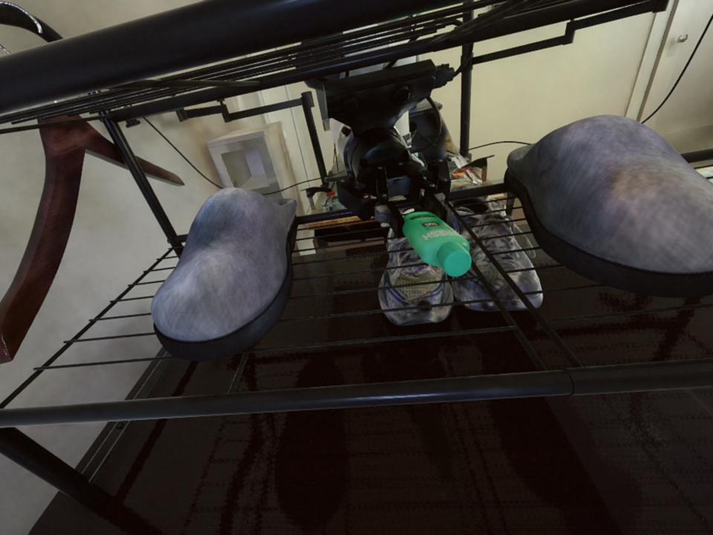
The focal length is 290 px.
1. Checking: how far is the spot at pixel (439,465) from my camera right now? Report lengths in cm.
26.2
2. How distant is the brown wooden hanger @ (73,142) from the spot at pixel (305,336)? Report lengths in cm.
35.0
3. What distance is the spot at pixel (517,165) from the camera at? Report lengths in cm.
32.4
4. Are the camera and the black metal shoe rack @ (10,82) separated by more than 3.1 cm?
Yes.
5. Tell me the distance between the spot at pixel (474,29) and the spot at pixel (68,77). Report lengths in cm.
27.1
